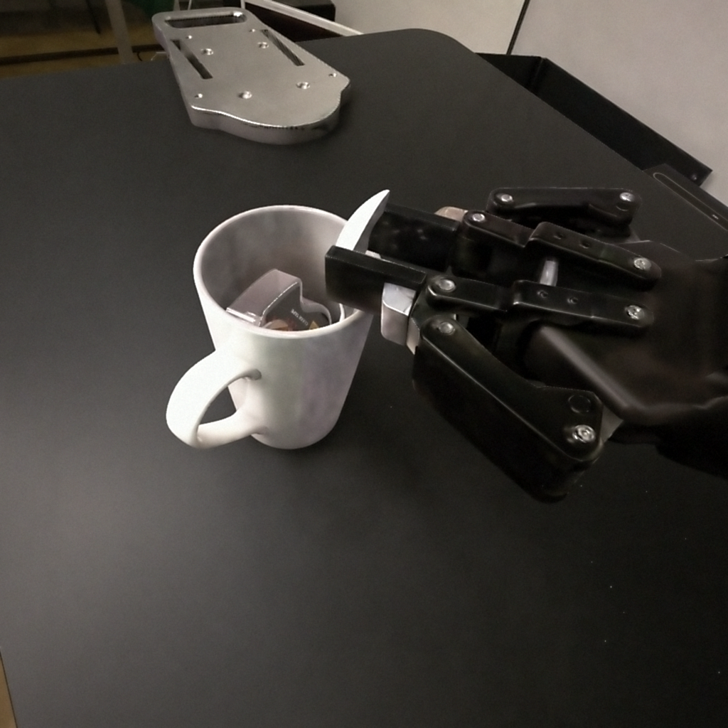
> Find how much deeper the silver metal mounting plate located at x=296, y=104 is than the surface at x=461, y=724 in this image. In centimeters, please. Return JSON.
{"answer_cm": 27.1}
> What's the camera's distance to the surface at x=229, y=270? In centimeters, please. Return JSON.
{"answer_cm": 24.1}
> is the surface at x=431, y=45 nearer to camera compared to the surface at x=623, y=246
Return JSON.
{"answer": false}
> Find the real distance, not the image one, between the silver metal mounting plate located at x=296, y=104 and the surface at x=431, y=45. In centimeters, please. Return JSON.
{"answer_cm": 31.2}
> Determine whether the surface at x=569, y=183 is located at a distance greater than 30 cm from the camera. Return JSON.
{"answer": true}
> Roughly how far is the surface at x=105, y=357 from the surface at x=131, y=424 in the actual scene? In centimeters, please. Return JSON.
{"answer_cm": 5.8}
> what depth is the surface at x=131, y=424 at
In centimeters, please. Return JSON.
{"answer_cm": 29.5}
